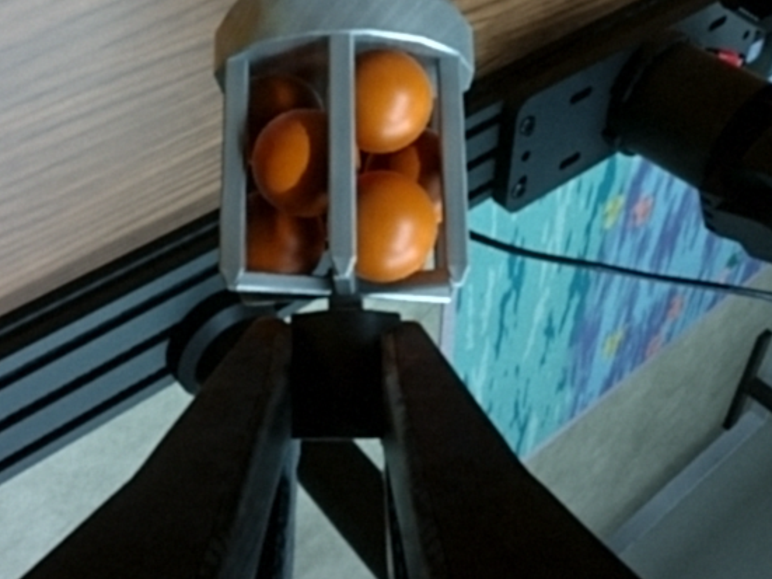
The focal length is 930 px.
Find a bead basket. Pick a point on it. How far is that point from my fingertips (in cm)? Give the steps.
Where the fingertips would meet: at (344, 373), depth ≈ 10.4 cm
Bead basket: at (338, 163), depth ≈ 9.2 cm
Ahead = object depth − fingertip depth = 9.2 − 10.4 = -1.2 cm
Right of the fingertips ≈ -0.1 cm
Down from the fingertips ≈ -2.4 cm
Distance = √(ahead² + right² + down²) = √((-1.2)² + (-0.1)² + (-2.4)²) = 2.7 cm
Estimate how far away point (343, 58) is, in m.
0.10
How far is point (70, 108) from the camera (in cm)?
30.4
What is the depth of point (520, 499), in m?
0.06
